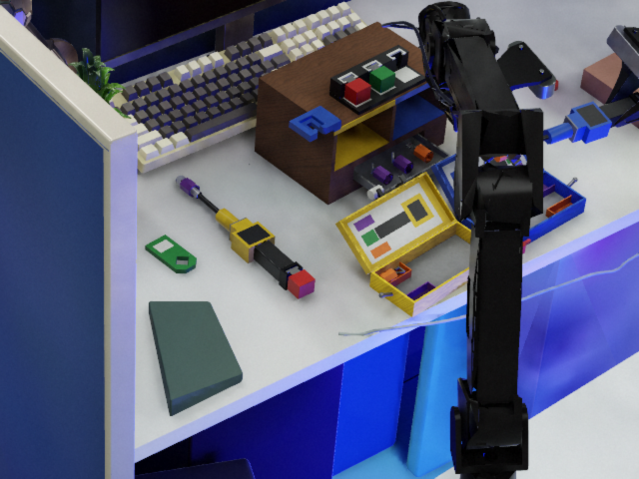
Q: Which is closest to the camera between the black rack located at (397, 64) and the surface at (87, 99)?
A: The closer one is the surface at (87, 99).
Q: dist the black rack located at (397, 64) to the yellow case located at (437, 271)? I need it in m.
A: Around 0.30m.
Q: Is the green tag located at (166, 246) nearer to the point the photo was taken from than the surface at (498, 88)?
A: no
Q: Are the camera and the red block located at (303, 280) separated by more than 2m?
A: yes
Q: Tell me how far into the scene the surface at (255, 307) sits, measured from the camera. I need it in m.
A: That's 2.40m.
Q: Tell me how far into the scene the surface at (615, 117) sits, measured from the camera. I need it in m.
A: It's about 2.52m away.
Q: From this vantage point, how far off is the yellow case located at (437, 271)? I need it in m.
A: The depth is 2.47m.
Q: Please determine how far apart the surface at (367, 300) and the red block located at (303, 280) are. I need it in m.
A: It comes to 0.09m.
